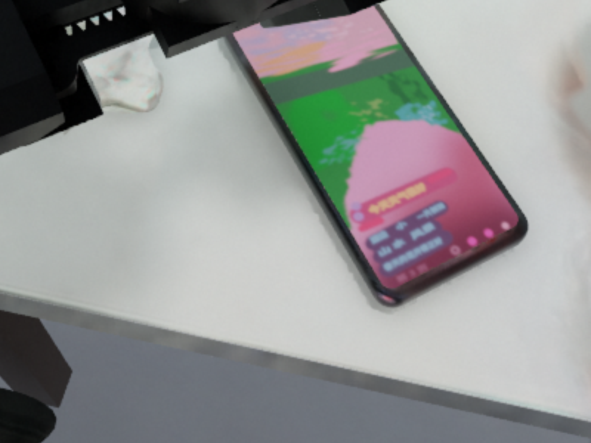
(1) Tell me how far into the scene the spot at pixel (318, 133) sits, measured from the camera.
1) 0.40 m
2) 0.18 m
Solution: 1
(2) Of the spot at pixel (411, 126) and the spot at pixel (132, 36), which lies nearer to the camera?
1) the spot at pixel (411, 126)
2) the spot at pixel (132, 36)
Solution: 2
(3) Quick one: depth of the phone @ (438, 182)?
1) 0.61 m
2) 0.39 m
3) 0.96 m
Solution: 2
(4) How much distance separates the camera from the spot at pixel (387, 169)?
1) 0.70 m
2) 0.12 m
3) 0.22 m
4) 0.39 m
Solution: 4
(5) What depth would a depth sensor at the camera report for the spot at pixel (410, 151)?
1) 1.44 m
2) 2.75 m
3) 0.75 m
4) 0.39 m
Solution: 4
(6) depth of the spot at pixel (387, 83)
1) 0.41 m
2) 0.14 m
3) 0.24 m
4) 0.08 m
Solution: 1
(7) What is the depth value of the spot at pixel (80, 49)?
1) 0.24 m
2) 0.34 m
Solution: 1
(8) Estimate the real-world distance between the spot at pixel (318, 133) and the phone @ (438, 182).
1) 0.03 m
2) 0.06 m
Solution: 2
